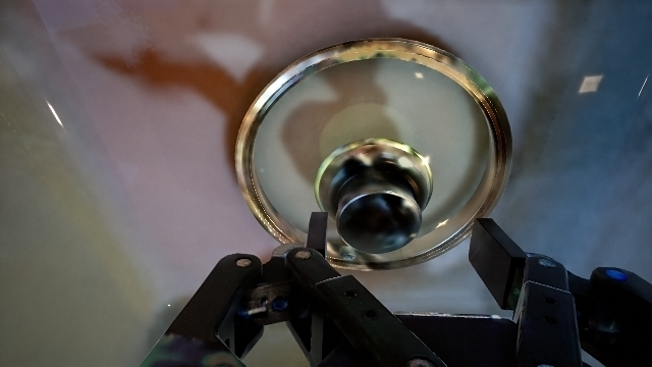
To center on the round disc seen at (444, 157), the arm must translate right.
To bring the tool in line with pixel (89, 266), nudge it left.
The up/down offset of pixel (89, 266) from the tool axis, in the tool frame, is 48 mm down.
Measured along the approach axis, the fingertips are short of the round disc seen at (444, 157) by 29 mm.
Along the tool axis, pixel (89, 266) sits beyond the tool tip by 44 mm.
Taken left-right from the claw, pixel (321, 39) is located 36 mm left.
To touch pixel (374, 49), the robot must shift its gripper 12 mm left, 80 mm up and 19 mm forward.
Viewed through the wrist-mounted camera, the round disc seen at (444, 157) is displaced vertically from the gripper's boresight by 28 mm up.
